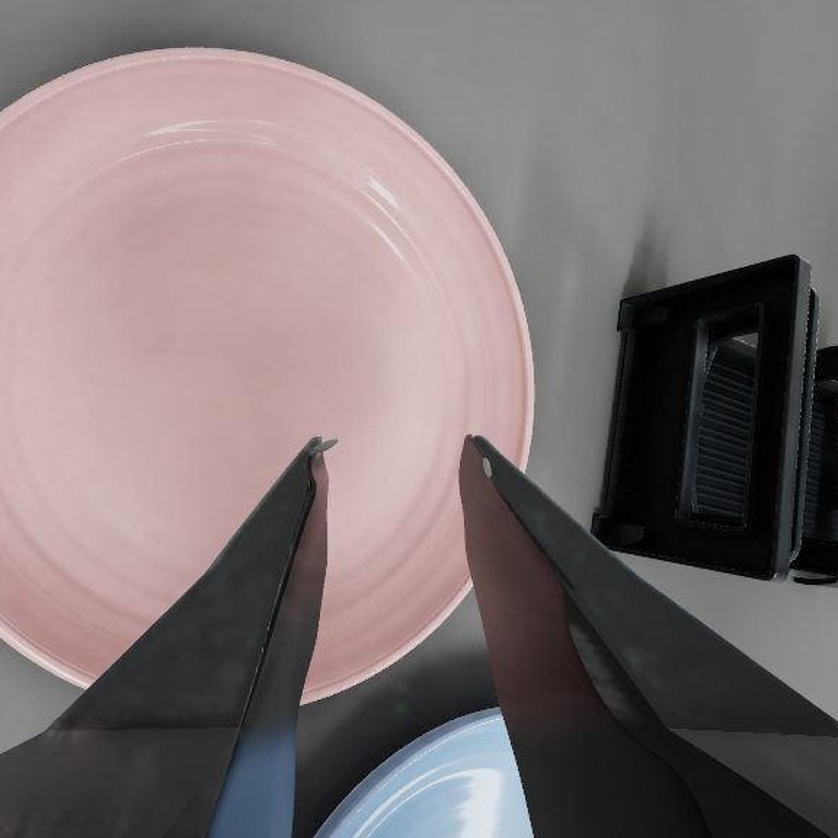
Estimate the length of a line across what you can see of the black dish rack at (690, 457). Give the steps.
True span ≈ 12.1 cm
Edges: (745, 577), (787, 254)
Span in the image = √((787 - 745)² + (577 - 254)²) = 326 px
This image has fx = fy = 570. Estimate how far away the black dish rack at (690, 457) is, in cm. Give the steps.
Depth = focal length × true span / span in the image = 570 × 12.1 / 326 = 21.2 cm
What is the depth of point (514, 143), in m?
0.25
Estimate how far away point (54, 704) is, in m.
0.17
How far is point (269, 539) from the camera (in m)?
0.07
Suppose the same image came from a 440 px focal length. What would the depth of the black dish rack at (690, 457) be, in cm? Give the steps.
Depth = focal length × true span / span in the image = 440 × 12.1 / 326 = 16.3 cm
